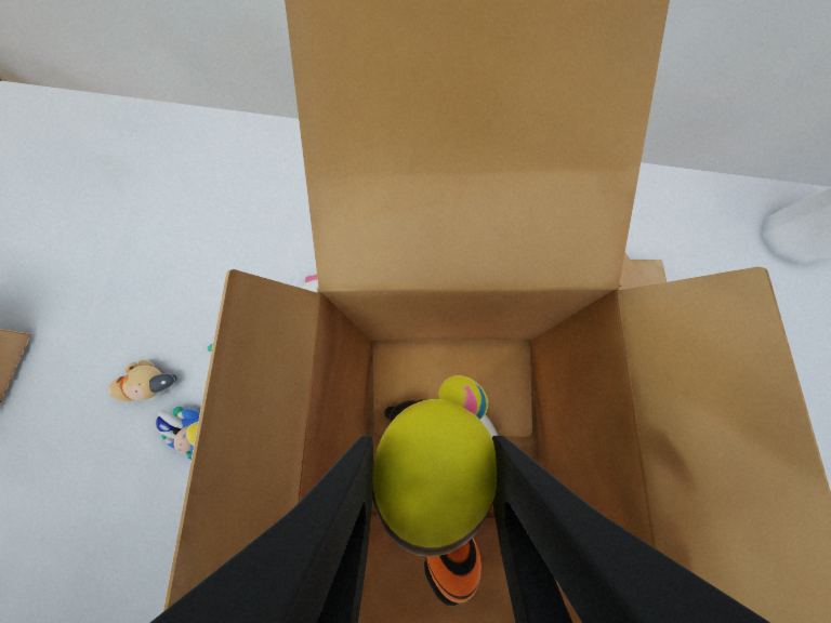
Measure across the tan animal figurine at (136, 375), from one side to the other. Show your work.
Actual size ≈ 4.0 cm
Edges: (129, 363), (150, 397)
Size in the image = √((150 - 129)² + (397 - 363)²) = 40 px
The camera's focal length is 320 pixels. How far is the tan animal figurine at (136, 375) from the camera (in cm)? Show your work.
Distance = focal length · actual size / size in the image = 320 · 4.0 / 40 = 32.0 cm
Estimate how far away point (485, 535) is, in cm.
23.7
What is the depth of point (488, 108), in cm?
14.1
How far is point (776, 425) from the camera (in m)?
0.106
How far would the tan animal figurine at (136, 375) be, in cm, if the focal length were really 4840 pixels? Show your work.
Distance = focal length · actual size / size in the image = 4840 · 4.0 / 40 = 484.0 cm
